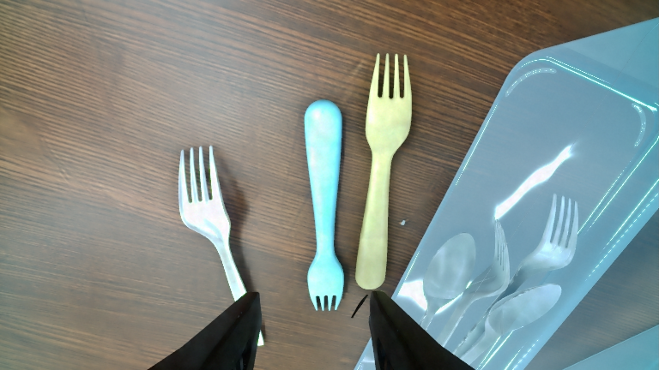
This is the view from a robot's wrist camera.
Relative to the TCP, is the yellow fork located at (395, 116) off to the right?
yes

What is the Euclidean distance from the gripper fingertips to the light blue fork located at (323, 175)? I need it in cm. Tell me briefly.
Roughly 8.2 cm.

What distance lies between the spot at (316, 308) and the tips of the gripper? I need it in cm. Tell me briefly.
My estimate: 12.0 cm.

